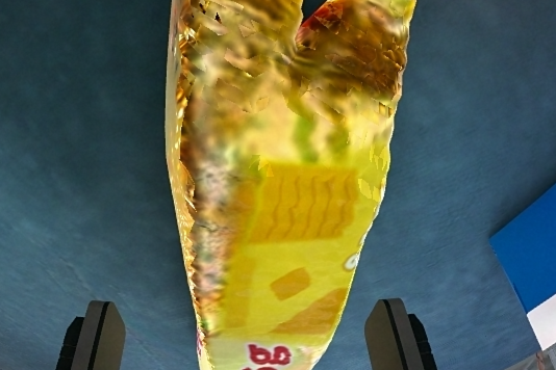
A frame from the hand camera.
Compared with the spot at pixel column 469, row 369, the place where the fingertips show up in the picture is higher.
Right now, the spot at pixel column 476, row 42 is 11.9 centimeters from the gripper tips.
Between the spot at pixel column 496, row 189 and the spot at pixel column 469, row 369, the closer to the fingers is the spot at pixel column 496, row 189.
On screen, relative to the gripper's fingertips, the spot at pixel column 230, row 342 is lower.
